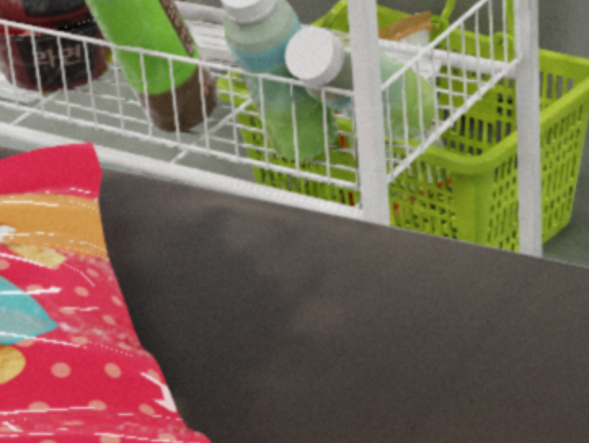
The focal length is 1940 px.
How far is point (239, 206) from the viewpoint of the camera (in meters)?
0.735

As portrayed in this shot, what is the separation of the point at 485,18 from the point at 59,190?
1527mm

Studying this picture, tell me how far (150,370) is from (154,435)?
0.124 feet

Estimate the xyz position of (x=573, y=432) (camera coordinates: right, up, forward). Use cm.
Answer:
(8.6, -6.5, 60.1)

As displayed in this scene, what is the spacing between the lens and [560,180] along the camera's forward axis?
6.705ft

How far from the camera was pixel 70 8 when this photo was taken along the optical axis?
1.584 m

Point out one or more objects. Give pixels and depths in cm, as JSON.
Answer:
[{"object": "snack rack", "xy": [363, 74], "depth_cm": 134.6}]

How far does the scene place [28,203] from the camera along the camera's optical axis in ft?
2.218

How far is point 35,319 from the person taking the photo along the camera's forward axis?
604mm

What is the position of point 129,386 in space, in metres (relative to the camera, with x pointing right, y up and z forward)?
(-0.050, -0.050, 0.587)

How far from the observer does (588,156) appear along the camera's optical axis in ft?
7.329

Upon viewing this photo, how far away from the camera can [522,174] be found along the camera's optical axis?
5.358 ft

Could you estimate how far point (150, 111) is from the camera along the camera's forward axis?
1.531m

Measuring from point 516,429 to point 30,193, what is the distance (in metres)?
0.196

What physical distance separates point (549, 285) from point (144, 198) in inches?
6.52
